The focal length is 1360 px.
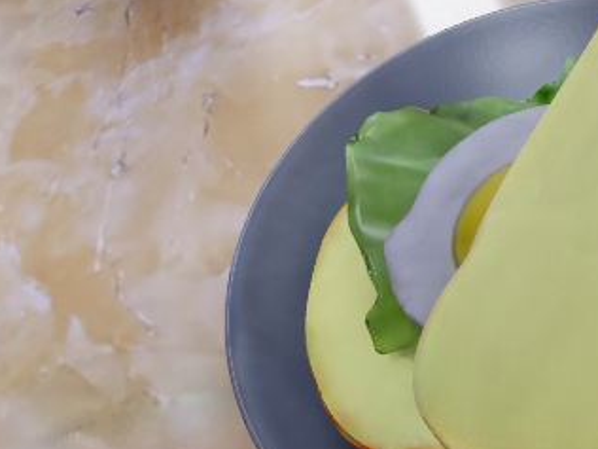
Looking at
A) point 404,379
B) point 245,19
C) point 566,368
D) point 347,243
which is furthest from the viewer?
point 245,19

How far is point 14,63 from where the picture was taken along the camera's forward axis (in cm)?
46.9

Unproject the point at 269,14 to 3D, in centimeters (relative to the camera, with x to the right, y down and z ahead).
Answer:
(-1.0, -6.9, 44.6)

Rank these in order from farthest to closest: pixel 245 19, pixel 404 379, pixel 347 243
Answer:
1. pixel 245 19
2. pixel 347 243
3. pixel 404 379

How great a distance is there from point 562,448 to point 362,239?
14.9 cm

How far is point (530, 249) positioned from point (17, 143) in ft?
0.834

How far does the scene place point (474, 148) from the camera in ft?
1.111

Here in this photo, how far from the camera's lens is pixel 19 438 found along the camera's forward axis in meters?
0.375

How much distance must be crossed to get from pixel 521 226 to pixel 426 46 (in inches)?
6.22

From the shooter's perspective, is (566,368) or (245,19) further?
(245,19)

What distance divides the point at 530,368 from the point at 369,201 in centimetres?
13.4

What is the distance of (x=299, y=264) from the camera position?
0.366 m

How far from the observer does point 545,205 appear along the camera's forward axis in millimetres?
234

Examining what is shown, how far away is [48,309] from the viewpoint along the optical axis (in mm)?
399

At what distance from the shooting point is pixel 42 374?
0.385 m

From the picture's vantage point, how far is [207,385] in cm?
36.7

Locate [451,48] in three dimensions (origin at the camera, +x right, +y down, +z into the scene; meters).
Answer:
(0.044, -0.050, 0.387)

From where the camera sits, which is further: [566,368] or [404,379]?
[404,379]

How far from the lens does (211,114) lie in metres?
0.427

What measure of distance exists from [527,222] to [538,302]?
0.078 feet

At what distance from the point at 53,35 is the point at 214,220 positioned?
114 millimetres

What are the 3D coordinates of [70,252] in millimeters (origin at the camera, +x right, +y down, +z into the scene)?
(-68, 8, 409)
